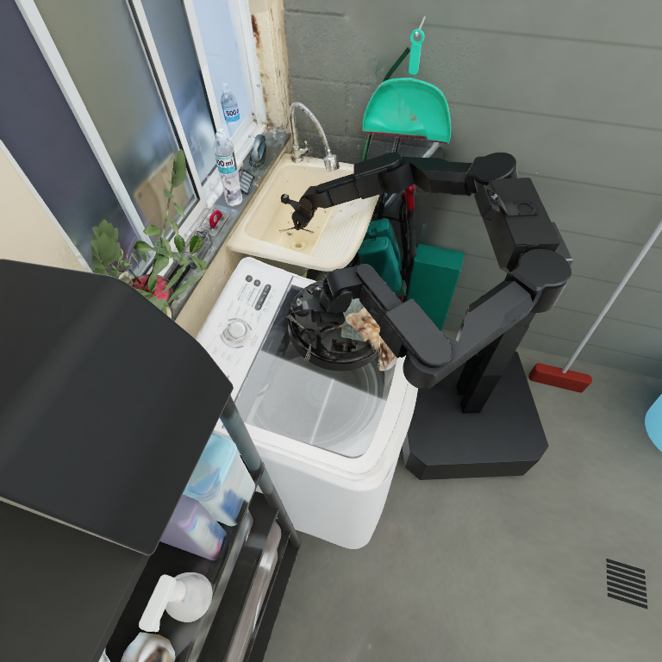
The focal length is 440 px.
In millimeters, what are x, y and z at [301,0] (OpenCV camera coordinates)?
(-97, -1083, 1453)

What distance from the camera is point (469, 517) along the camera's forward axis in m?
2.000

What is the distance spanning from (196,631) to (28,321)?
71.6 centimetres

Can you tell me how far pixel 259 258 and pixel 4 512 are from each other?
114.8cm

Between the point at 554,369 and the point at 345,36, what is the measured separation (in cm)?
181.7

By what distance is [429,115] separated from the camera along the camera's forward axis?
151.1 centimetres

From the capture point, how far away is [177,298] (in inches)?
50.71

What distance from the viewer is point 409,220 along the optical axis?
1920mm

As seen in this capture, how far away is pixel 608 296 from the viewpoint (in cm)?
203.6

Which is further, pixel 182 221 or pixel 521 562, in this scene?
pixel 521 562

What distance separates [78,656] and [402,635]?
157.3 cm

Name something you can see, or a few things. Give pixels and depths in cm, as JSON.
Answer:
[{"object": "green dustpan", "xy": [396, 117], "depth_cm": 154.4}, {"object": "white top loading washing machine", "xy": [358, 508], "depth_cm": 133.4}]

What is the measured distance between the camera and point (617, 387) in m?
2.352

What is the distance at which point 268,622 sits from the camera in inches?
69.59

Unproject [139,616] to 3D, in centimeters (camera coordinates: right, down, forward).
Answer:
(-39.1, 58.3, 90.5)

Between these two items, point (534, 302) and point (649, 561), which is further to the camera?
point (649, 561)

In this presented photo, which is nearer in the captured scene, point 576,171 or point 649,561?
point 576,171

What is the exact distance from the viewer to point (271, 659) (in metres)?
1.722
